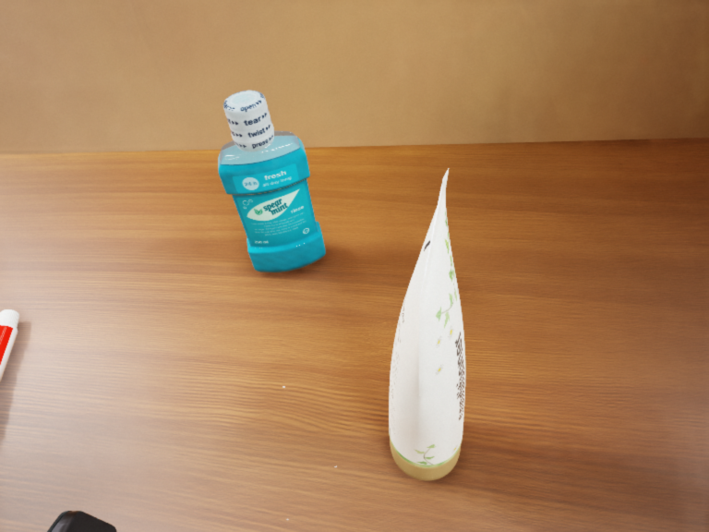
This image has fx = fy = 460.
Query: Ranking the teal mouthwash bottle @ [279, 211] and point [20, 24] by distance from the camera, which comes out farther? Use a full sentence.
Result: Between the teal mouthwash bottle @ [279, 211] and point [20, 24], the more distant from the lens is point [20, 24].
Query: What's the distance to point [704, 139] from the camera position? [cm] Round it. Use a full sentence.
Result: From the viewpoint of this photo, point [704, 139] is 54 cm away.
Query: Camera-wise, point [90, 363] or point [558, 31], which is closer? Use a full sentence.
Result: In this photo, of point [90, 363] and point [558, 31], the one closer to the camera is point [90, 363].
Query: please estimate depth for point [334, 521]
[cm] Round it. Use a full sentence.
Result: Looking through the camera, point [334, 521] is about 30 cm away.
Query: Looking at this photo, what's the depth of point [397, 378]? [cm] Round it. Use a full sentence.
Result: Point [397, 378] sits 22 cm from the camera.
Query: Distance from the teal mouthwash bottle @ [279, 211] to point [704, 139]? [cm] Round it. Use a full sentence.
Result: The estimated distance from the teal mouthwash bottle @ [279, 211] to point [704, 139] is 51 cm.
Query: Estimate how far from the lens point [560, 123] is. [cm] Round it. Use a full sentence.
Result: Point [560, 123] sits 55 cm from the camera.
